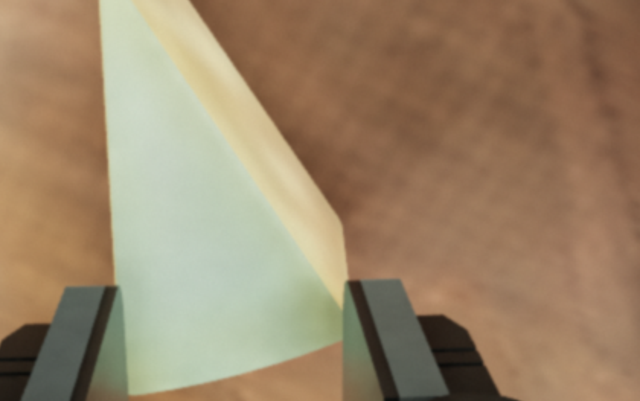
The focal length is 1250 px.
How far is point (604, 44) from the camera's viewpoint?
19.6 centimetres

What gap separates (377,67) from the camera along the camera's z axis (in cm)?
19.6

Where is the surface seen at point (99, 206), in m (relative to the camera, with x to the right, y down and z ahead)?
(-0.036, 0.001, 0.202)

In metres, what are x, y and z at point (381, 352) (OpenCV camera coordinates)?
(0.007, 0.016, 0.134)

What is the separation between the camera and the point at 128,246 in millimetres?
163

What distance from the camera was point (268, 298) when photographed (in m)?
0.168

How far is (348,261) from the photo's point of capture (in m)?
0.206

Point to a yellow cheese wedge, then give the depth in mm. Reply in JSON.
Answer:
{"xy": [204, 299], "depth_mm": 167}

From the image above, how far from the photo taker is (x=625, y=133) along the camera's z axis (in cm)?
20.0

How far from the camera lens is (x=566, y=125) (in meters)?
0.199

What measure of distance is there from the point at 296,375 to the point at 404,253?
0.028 m

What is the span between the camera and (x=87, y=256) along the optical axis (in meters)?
0.205

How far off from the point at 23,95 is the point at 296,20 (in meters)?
0.044
